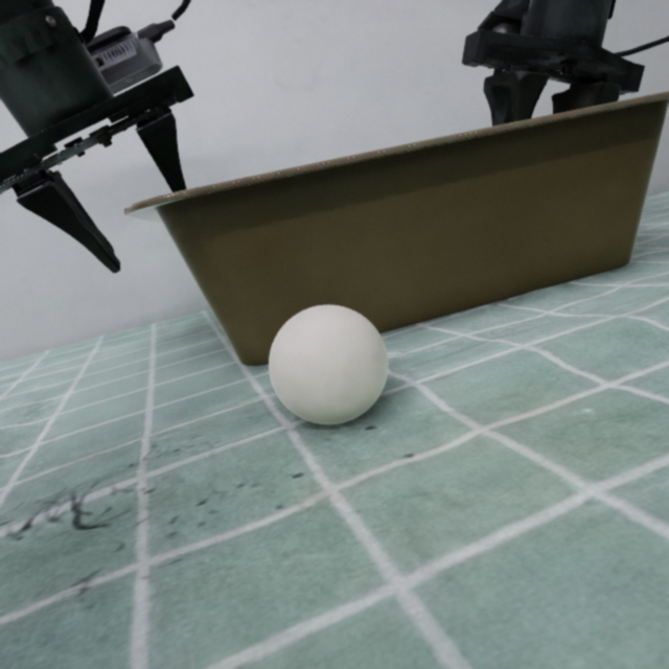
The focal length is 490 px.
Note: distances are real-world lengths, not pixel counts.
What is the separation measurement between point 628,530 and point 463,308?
189 millimetres

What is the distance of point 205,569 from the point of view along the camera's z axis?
10.9 cm

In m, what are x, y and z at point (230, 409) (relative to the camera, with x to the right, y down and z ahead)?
(-0.042, 0.030, 0.198)

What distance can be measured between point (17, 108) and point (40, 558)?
0.850 ft

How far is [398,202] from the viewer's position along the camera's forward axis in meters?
0.239

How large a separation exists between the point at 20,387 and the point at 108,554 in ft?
0.863

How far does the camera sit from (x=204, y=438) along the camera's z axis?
17.5cm

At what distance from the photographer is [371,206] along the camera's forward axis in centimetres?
23.6

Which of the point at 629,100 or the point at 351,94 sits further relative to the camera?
the point at 351,94

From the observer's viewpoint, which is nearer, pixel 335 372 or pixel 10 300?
pixel 335 372

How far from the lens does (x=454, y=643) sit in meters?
0.079

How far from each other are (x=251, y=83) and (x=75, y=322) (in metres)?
0.284

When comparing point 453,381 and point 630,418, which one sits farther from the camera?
point 453,381

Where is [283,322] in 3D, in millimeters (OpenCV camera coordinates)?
(-25, -6, 247)

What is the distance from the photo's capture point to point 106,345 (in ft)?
1.383

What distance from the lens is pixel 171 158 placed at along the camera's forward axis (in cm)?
31.5

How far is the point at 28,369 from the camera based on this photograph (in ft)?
1.286
